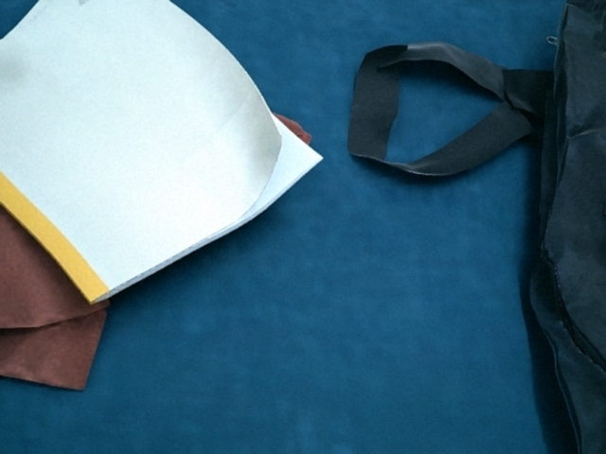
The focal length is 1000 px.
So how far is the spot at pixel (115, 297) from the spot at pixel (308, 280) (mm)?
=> 100
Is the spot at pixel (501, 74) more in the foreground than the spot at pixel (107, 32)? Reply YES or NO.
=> NO
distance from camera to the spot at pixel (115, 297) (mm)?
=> 497
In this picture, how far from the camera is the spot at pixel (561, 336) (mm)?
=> 509
